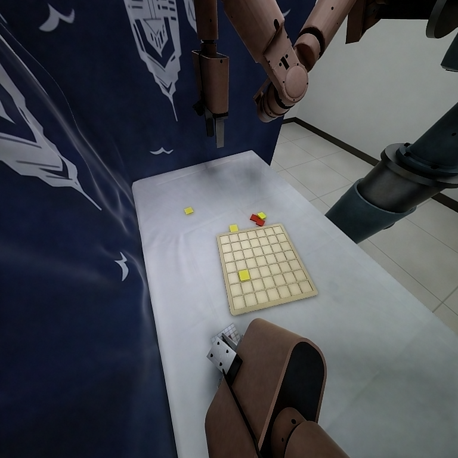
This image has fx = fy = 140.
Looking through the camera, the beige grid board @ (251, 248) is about 16.1 in away.
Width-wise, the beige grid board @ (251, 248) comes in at 8.8 in.
